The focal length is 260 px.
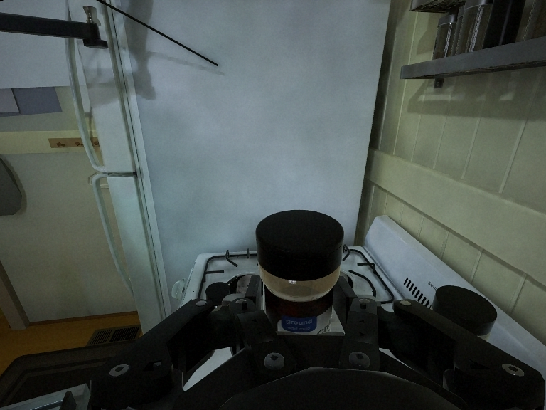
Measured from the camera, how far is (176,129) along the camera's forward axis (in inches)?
26.87

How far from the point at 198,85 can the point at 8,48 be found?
120.2 cm

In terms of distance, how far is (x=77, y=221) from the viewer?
153.4cm

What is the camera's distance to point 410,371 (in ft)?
0.271

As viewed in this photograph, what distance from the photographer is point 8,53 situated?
3.956 feet

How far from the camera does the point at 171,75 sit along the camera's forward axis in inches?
25.07

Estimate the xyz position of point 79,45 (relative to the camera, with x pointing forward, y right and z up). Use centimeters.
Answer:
(59.4, -42.7, 35.3)

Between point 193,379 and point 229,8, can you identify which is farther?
point 229,8

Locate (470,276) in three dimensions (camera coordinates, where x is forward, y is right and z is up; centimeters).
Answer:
(51.4, 40.3, -14.6)

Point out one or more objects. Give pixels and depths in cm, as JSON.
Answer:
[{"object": "stove grate", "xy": [203, 280], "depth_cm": 65.3}, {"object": "fridge door", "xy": [131, 201], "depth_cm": 73.7}]

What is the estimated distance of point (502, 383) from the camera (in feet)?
0.246

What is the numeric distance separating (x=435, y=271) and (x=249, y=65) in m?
0.638

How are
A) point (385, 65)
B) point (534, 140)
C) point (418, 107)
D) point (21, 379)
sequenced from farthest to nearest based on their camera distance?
point (21, 379)
point (385, 65)
point (418, 107)
point (534, 140)

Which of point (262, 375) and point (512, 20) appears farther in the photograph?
point (512, 20)

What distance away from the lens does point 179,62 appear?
0.628m

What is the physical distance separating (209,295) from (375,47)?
0.710 meters

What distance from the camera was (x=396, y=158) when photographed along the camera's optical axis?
28.01 inches

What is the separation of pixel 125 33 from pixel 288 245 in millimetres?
704
